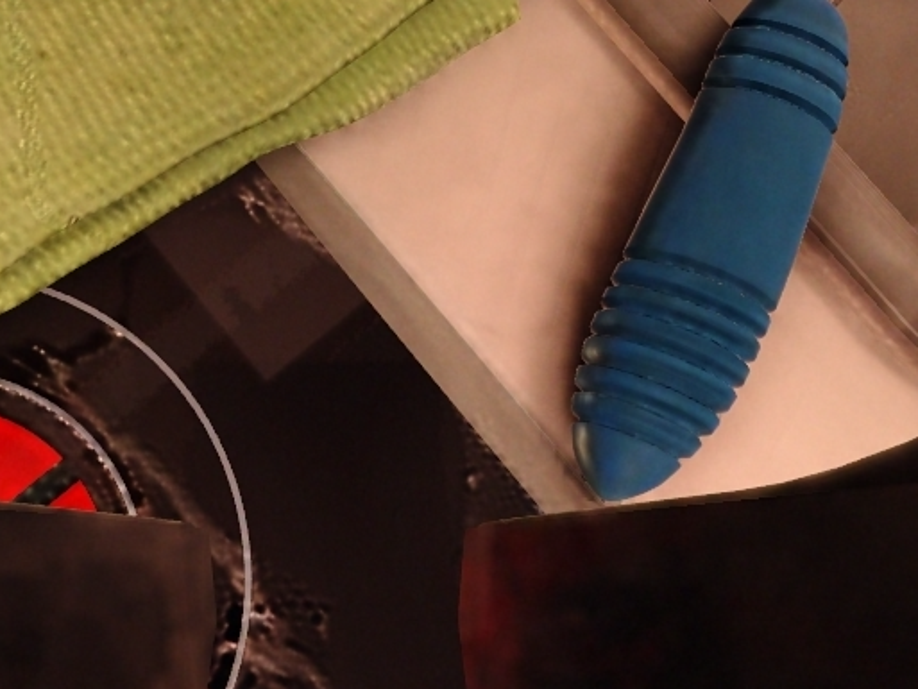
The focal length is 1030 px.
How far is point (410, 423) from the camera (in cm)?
15.2
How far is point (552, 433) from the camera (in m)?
0.157
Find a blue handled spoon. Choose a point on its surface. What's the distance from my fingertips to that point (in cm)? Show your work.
Where the fingertips would meet: pixel (337, 570), depth ≈ 9.4 cm
Blue handled spoon: pixel (768, 176), depth ≈ 14.3 cm
Ahead = object depth - fingertip depth = 14.3 - 9.4 = 4.9 cm
Right of the fingertips ≈ 6.0 cm
Down from the fingertips ≈ -4.5 cm
Distance = √(ahead² + right² + down²) = √(4.9² + 6.0² + (-4.5)²) = 9.0 cm
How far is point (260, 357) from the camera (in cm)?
15.3
